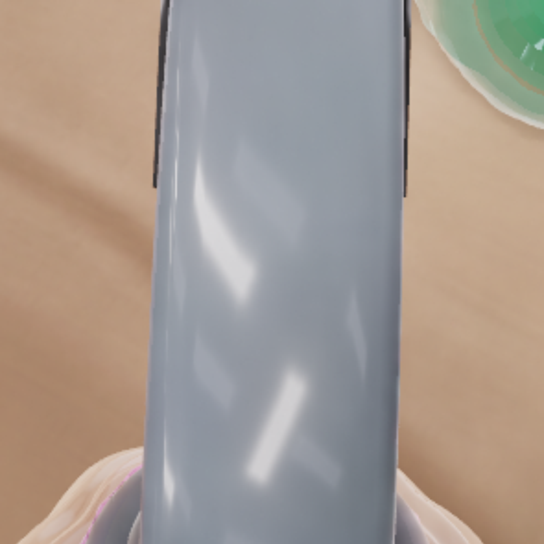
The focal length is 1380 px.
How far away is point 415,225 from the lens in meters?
0.28

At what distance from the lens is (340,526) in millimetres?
70

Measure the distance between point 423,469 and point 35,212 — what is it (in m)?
0.09

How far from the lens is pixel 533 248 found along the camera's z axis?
11.18 inches

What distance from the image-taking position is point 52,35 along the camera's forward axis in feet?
1.00

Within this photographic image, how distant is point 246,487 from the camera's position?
0.229ft

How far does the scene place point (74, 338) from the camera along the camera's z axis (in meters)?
0.27

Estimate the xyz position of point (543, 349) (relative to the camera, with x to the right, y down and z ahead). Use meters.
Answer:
(0.054, 0.015, 0.274)

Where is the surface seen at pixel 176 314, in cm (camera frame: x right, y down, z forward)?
(-0.5, 0.2, 7.0)

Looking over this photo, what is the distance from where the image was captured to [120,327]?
0.897 feet

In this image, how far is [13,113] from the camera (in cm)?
29.5

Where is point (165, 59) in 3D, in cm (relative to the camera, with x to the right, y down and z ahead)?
(-0.6, -1.1, 7.5)

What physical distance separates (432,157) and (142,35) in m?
0.07

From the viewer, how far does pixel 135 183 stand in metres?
0.29

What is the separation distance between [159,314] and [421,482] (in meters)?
0.20

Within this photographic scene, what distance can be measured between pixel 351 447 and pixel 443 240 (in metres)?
0.22
